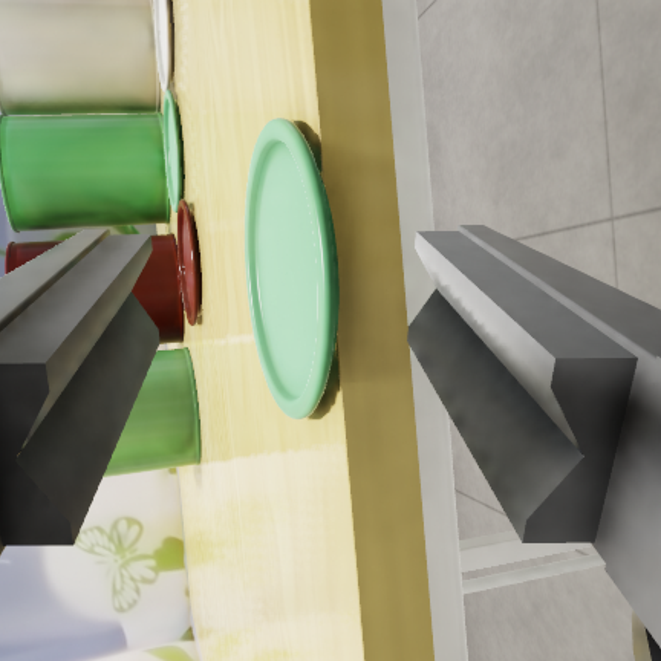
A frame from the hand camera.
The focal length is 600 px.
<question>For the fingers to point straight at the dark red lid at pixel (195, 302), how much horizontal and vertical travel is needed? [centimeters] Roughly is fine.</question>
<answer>5 cm to the left, 9 cm down</answer>
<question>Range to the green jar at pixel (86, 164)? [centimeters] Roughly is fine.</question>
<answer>51 cm</answer>
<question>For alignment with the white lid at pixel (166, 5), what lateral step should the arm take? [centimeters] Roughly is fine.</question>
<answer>7 cm to the left</answer>
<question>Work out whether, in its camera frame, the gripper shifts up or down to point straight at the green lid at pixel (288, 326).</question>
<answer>Down</answer>
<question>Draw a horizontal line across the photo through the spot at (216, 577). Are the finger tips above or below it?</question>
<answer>Above</answer>
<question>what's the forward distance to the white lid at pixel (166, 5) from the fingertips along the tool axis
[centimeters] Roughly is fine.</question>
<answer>34 cm</answer>
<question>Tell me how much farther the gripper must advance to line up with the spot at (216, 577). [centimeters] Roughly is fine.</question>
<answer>26 cm</answer>
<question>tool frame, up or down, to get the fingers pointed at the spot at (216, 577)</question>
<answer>Down</answer>
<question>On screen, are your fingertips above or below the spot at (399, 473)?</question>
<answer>Above</answer>
